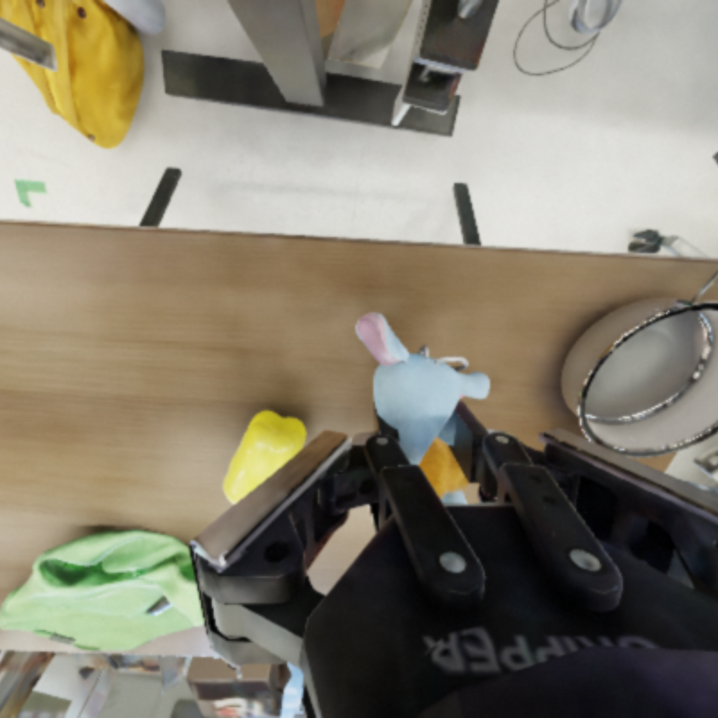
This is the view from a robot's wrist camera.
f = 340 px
How would you describe where the green cloth at (x=110, y=609) is, relative to the fingers, on all three gripper axes? In mm, please. Answer: 260 mm to the left, 243 mm down, 88 mm forward
How would you describe where the steel pot at (x=702, y=363) is, relative to the fingers, on all three gripper axes? In mm, please. Answer: 188 mm to the right, 15 mm up, 54 mm forward
